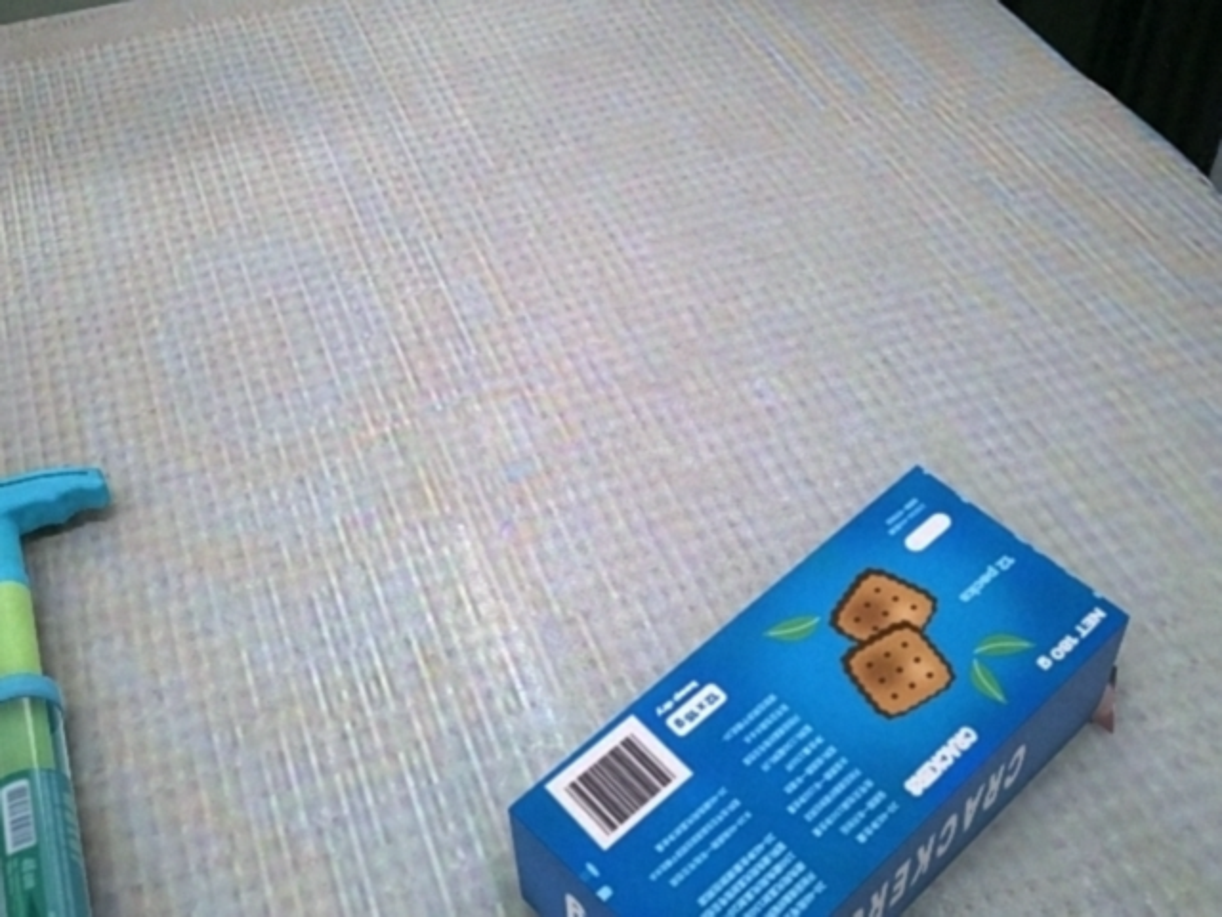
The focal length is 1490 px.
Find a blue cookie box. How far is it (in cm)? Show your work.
Position in the image: (825, 799)
Opposite edges: (720, 630), (931, 882)
Size in pixels = √((931 - 720)² + (882 - 630)²) = 329 px
True size ≈ 10.9 cm
Depth = focal length × true size / size in pixels = 1490 × 10.9 / 329 = 49.4 cm
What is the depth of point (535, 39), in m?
0.918
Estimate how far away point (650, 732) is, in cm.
48.9
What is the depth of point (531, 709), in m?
0.565
